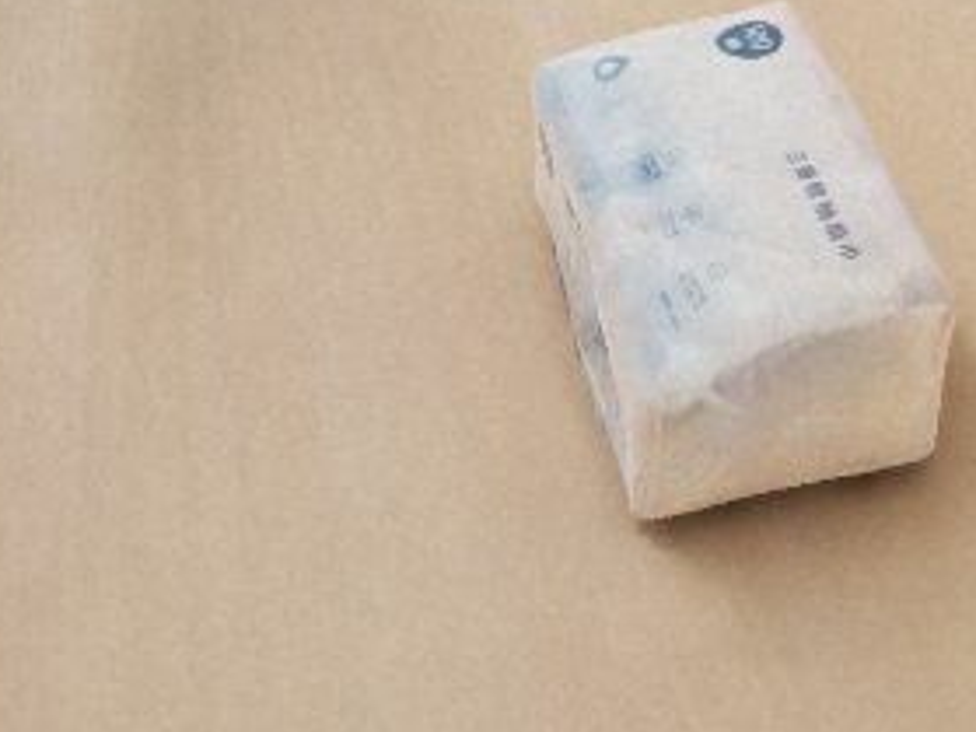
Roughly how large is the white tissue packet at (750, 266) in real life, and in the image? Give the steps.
Real size ≈ 14.9 cm
Edge pixels: (688, 21), (806, 482)
Size in the image = √((806 - 688)² + (482 - 21)²) = 476 px
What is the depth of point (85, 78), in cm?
56.5
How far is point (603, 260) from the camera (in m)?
0.366
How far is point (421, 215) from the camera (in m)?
0.483
